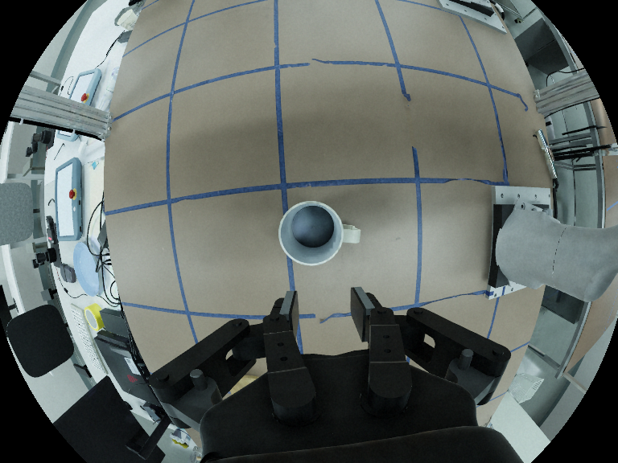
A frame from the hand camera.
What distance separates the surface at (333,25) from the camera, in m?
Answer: 0.320
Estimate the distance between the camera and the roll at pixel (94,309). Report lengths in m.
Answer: 0.497
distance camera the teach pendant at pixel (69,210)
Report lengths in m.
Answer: 0.448
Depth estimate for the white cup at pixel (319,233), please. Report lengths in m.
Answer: 0.367
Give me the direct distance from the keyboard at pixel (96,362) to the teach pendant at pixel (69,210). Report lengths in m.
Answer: 0.731
